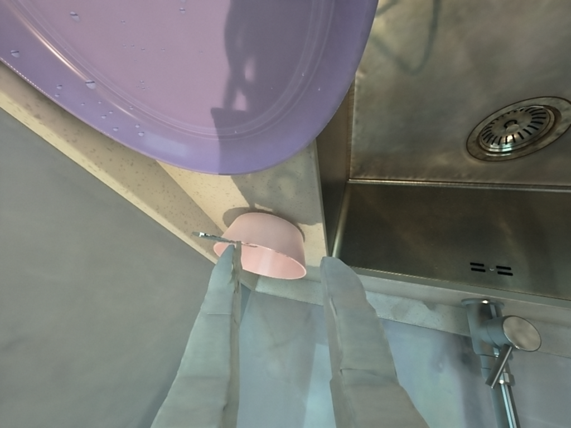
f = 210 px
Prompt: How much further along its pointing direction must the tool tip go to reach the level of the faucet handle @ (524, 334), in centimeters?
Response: 4.7 centimeters from the fingertips.

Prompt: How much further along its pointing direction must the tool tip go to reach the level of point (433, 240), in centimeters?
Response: 19.6 centimeters from the fingertips.

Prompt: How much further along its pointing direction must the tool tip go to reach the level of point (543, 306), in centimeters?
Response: 8.5 centimeters from the fingertips.

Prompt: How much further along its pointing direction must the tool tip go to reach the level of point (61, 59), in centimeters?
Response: 9.6 centimeters from the fingertips.

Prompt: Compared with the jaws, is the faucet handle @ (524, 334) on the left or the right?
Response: From what I can see, right.

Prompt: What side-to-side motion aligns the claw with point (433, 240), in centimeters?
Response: Probably 26.2 centimeters right.

